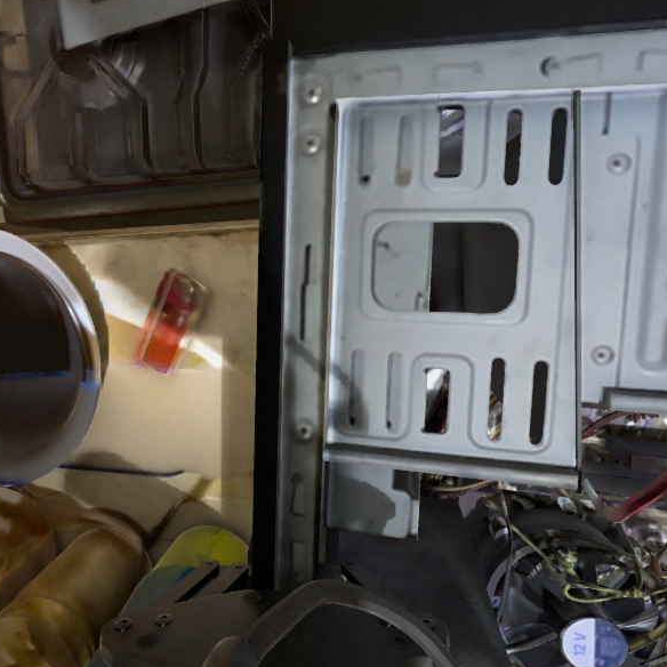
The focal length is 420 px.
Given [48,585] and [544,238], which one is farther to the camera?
[48,585]

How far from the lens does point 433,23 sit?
11.1 centimetres

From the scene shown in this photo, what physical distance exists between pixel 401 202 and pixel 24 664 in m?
0.364

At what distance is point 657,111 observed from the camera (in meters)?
0.124

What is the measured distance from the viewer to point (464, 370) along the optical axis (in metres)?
0.142

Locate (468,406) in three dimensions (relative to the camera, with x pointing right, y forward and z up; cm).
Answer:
(4.3, 14.4, -2.3)

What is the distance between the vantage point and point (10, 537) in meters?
0.329

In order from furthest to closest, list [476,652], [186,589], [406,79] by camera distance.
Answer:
[476,652]
[186,589]
[406,79]

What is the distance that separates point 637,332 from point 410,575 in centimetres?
15.6

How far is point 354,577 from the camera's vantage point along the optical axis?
150 millimetres

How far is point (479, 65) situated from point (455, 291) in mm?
189

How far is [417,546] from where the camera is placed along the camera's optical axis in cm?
24.3

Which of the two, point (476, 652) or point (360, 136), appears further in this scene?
point (476, 652)

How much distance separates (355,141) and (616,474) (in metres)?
0.261

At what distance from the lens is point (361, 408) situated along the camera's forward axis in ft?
0.485

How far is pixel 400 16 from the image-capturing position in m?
0.112

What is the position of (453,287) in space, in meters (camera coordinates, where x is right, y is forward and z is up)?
(0.080, 0.292, 0.033)

